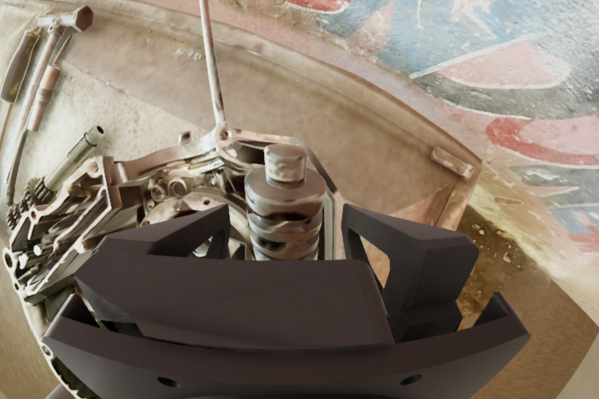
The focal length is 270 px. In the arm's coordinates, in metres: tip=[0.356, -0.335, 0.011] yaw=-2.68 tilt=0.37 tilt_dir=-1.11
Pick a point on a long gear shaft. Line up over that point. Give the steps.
Long gear shaft: at (88, 141)
Going straight down, the gripper lands at: (285, 208)
Offset right in the image ≈ -0.200 m
Offset up in the image ≈ 0.055 m
Image right, in the arm's axes = (cos(yaw), sin(yaw)) = (cos(-2.68), sin(-2.68)) = (-0.895, -0.445)
Image up, in the arm's axes = (-sin(yaw), cos(yaw)) = (0.445, -0.895)
Move = offset right × image right + offset up × image up = -0.200 × (-0.895, -0.445) + 0.055 × (0.445, -0.895) = (0.203, 0.040) m
Goal = tip + move = (0.356, -0.335) + (0.203, 0.040) = (0.559, -0.295) m
Length of the move = √(0.203² + 0.040²) = 0.207 m
Already lined up (within 0.02 m)? 0.207 ≥ 0.02, so no
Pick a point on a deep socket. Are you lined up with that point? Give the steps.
Deep socket: at (36, 121)
Going straight down, the gripper lands at: (285, 208)
Offset right in the image ≈ -0.309 m
Offset up in the image ≈ 0.091 m
Image right, in the arm's axes = (cos(yaw), sin(yaw)) = (cos(-2.68), sin(-2.68)) = (-0.895, -0.445)
Image up, in the arm's axes = (-sin(yaw), cos(yaw)) = (0.445, -0.895)
Move = offset right × image right + offset up × image up = -0.309 × (-0.895, -0.445) + 0.091 × (0.445, -0.895) = (0.317, 0.056) m
Goal = tip + move = (0.356, -0.335) + (0.317, 0.056) = (0.673, -0.279) m
Length of the move = √(0.317² + 0.056²) = 0.322 m
Lined up (within 0.02 m)? 0.322 ≥ 0.02, so no
